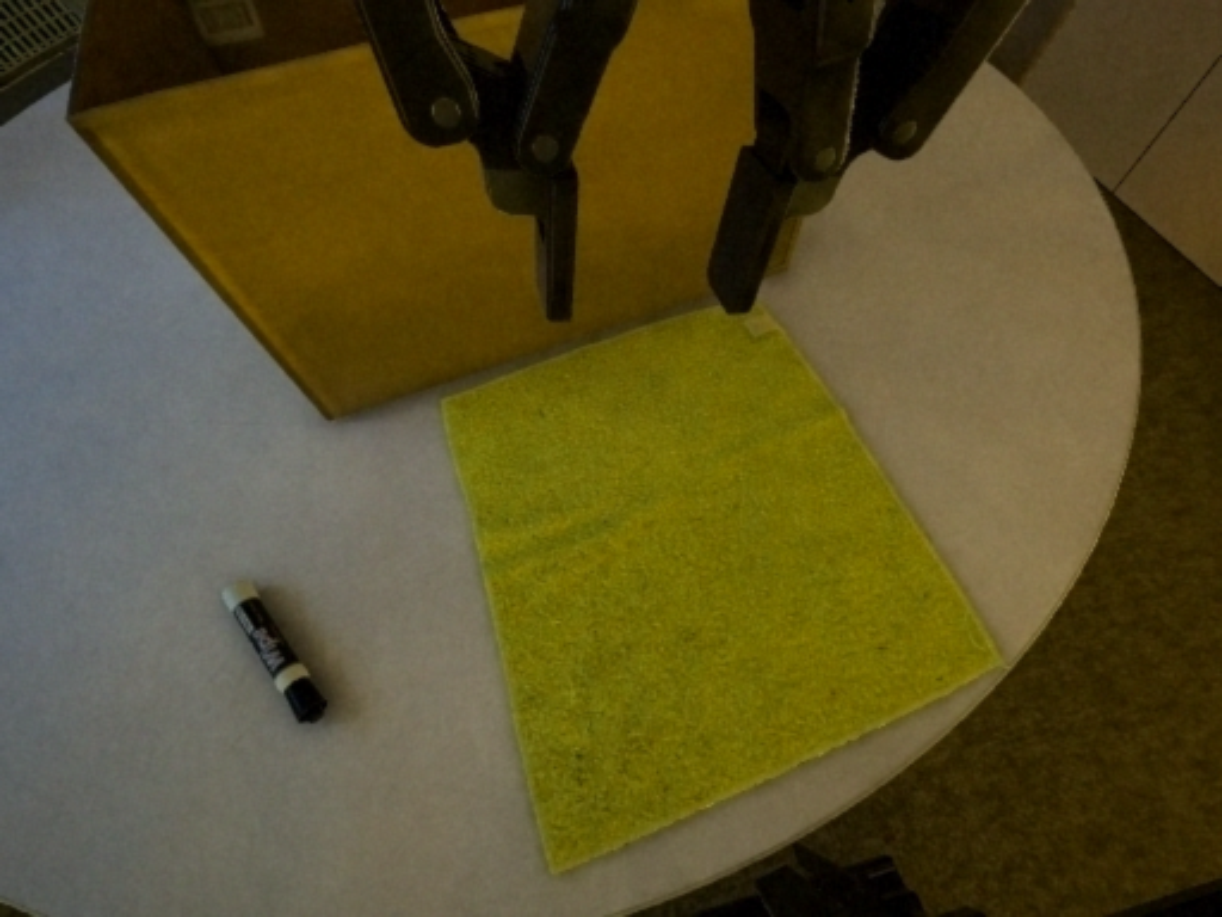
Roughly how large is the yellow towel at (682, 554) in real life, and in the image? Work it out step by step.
Actual size ≈ 36.2 cm
Opposite edges: (589, 344), (780, 773)
Size in the image = √((780 − 589)² + (773 − 344)²) = 470 px
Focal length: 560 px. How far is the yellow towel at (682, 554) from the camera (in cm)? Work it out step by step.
Depth = focal length × actual size / size in the image = 560 × 36.2 / 470 = 43.1 cm
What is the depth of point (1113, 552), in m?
1.129
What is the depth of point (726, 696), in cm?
36.5
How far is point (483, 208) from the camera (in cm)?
38.0
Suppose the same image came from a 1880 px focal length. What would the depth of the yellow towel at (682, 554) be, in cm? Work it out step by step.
Depth = focal length × actual size / size in the image = 1880 × 36.2 / 470 = 144.8 cm
